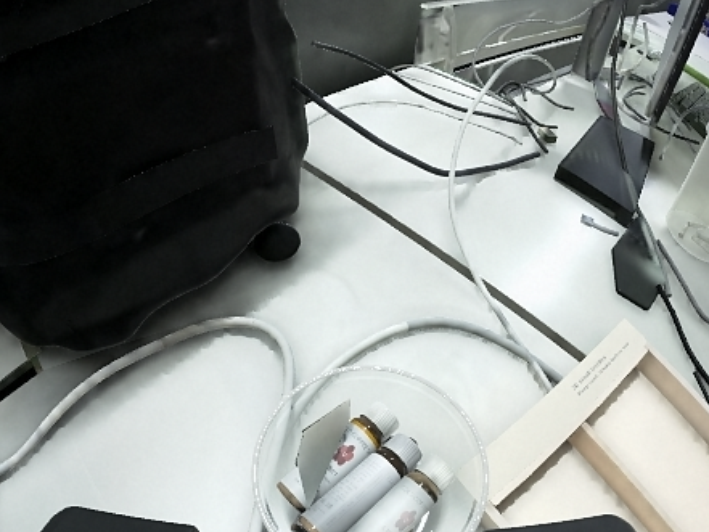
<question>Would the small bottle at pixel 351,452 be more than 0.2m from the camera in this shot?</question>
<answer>Yes</answer>
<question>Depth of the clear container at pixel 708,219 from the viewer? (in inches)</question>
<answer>15.8in or so.</answer>
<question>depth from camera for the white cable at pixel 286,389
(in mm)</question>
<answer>Roughly 286mm.</answer>
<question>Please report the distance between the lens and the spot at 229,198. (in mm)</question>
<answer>That's 341mm.</answer>
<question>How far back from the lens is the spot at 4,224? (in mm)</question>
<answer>Approximately 244mm.</answer>
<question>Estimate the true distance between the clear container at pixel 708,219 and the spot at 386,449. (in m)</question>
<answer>Somewhere around 0.436m.</answer>
